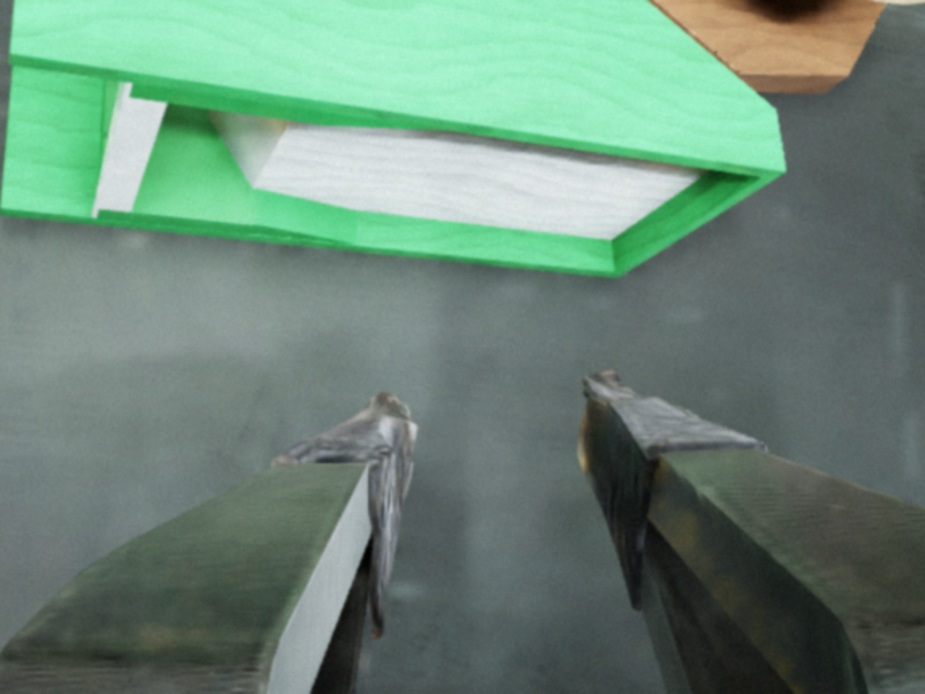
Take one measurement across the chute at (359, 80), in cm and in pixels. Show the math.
True size ≈ 13.2 cm
Endpoints: (9, 45), (777, 123)
Size in pixels = √((777 - 9)² + (123 - 45)²) = 772 px
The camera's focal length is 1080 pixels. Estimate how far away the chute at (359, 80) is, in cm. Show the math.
Distance from the camera = focal length × true size / size in pixels = 1080 × 13.2 / 772 = 18.5 cm
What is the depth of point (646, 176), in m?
0.216
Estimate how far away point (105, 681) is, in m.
0.074
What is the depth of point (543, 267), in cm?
24.0
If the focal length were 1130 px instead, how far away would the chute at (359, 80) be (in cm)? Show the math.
Distance from the camera = focal length × true size / size in pixels = 1130 × 13.2 / 772 = 19.3 cm
